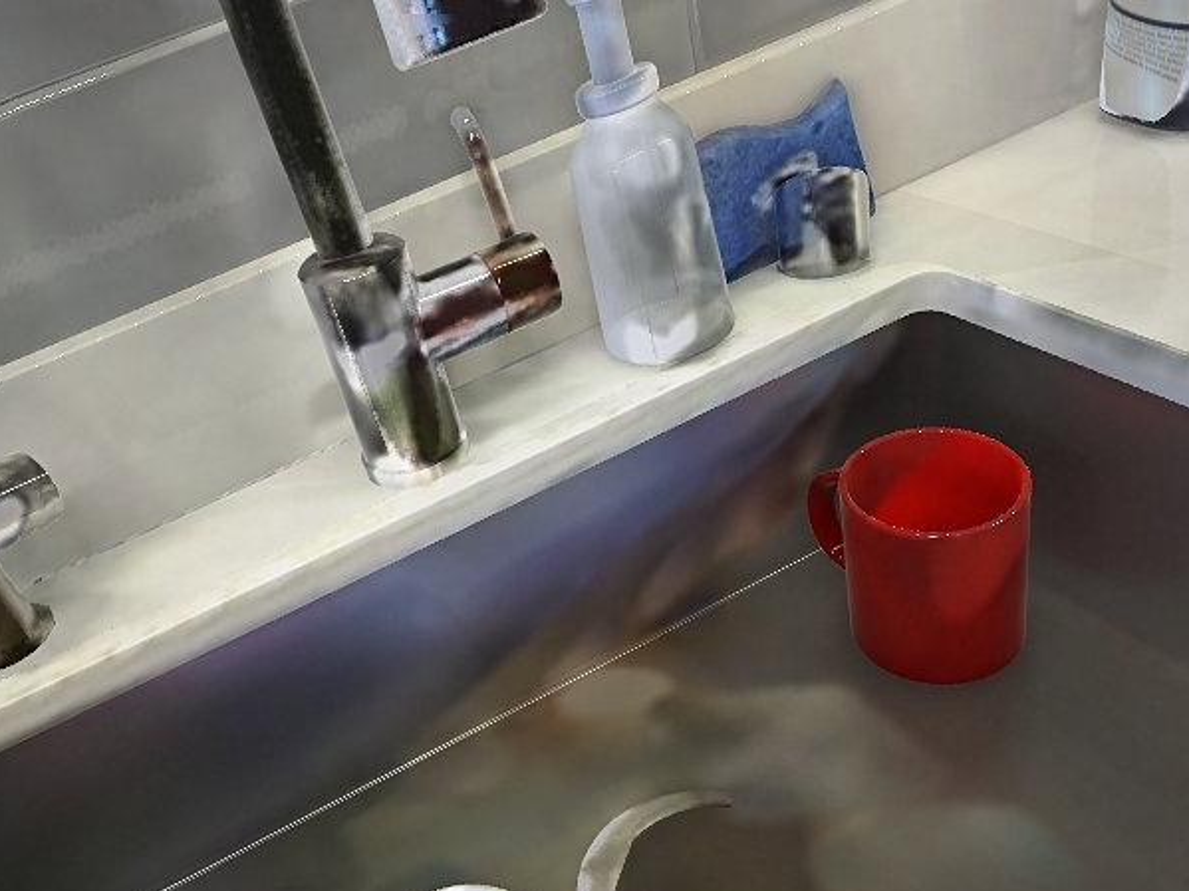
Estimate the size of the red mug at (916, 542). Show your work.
Real size ≈ 12.7 cm
Edges: (911, 680), (921, 428)
Apparent size = sqrt((921 - 911)^2 + (680 - 428)^2) = 252 px
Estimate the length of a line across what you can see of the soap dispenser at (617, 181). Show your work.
Real size ≈ 5.9 cm
Edges: (573, 191), (698, 165)
Apparent size = sqrt((698 - 573)^2 + (191 - 165)^2) = 128 px
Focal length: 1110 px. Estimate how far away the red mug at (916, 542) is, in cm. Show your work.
Depth = focal length * real size / apparent size = 1110 * 12.7 / 252 = 55.9 cm
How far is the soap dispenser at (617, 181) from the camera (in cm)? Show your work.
Depth = focal length * real size / apparent size = 1110 * 5.9 / 128 = 51.2 cm
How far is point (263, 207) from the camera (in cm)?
53.0
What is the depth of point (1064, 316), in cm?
50.6
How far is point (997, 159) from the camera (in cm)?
64.8
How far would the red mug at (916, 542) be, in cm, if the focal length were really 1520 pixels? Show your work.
Depth = focal length * real size / apparent size = 1520 * 12.7 / 252 = 76.6 cm
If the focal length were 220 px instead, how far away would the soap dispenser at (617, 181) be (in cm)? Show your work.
Depth = focal length * real size / apparent size = 220 * 5.9 / 128 = 10.1 cm
